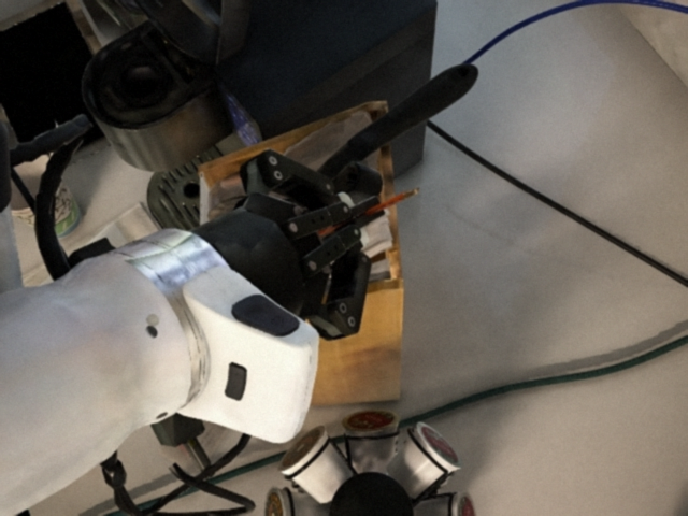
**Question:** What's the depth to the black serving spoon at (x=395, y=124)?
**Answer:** around 0.640 metres

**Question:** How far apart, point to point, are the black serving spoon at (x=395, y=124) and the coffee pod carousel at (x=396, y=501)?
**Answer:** around 0.295 metres

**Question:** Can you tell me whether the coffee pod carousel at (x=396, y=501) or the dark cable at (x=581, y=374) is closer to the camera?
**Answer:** the coffee pod carousel

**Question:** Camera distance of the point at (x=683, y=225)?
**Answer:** around 1.048 metres

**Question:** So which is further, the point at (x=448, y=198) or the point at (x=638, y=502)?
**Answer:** the point at (x=448, y=198)

